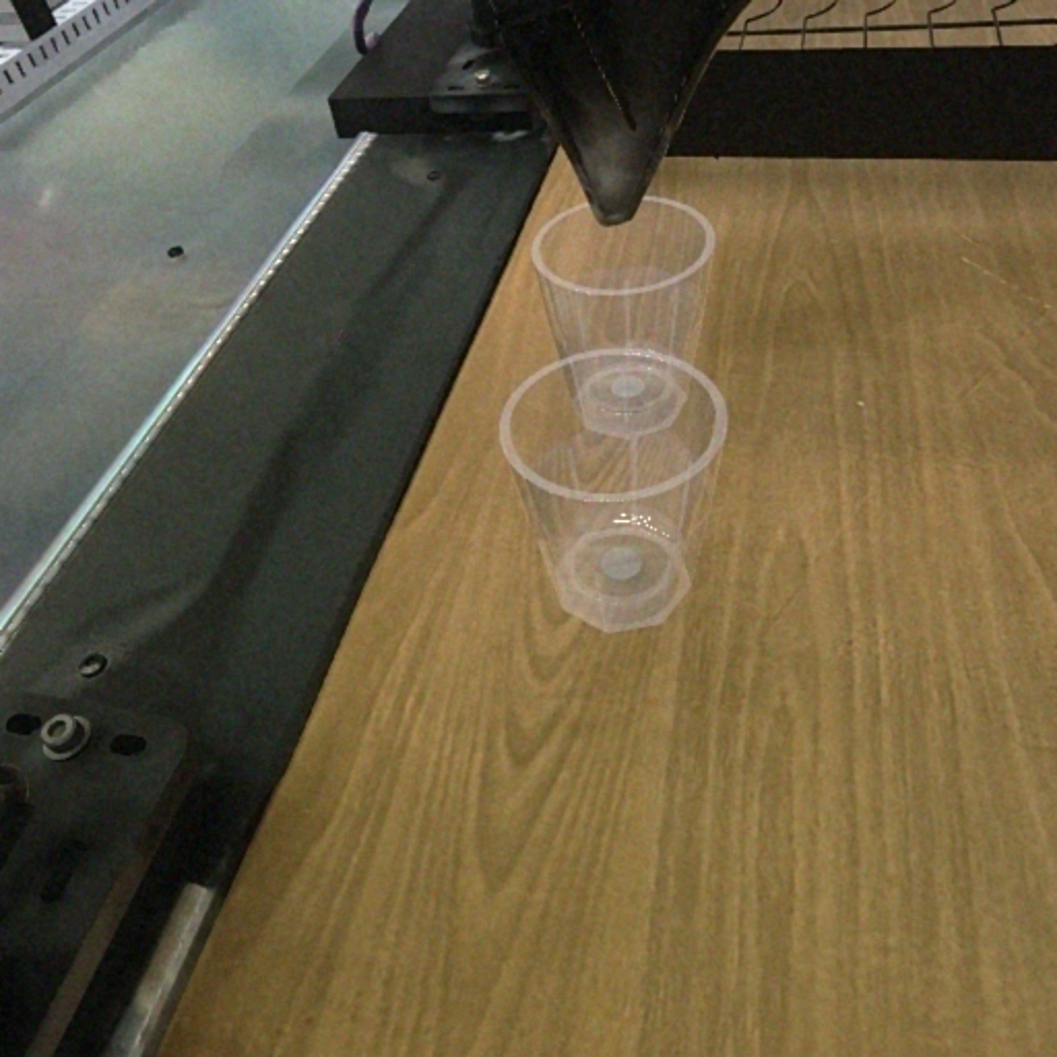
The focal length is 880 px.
Query: Let me know whether the clear cup near (x=651, y=463) exceeds 10 centimeters in width. (yes/no)
Result: No.
Query: What is the length of the clear cup near (x=651, y=463) at its widest or tallest, whichever is longer?
Result: Around 8.6 centimeters.
Query: Work out how far the clear cup near (x=651, y=463) is from the camera's viewpoint.
Result: Around 29.0 centimeters.
Query: please estimate depth for the black wire dish rack
Result: Around 40.7 centimeters.
